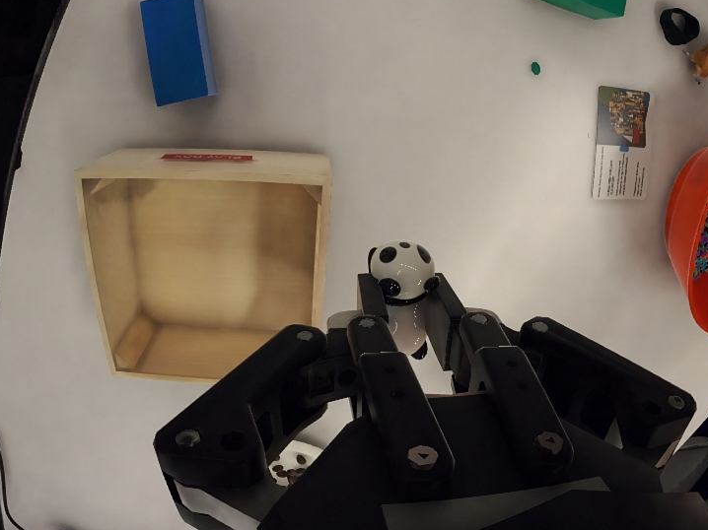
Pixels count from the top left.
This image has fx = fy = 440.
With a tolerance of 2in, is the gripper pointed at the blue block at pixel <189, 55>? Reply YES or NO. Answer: NO
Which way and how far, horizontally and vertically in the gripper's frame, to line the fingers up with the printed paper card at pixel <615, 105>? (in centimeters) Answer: You'd move 17.1cm right and 8.5cm up.
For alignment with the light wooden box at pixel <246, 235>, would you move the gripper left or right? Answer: Left, as far as I can tell.
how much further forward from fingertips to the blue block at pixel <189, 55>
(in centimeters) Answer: Approximately 8.0cm.
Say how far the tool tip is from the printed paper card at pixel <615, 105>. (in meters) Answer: 0.222m in a straight line.
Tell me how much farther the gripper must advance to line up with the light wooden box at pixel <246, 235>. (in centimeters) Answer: About 11.1cm.
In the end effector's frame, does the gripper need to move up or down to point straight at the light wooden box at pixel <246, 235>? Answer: It's down in the gripper's frame.
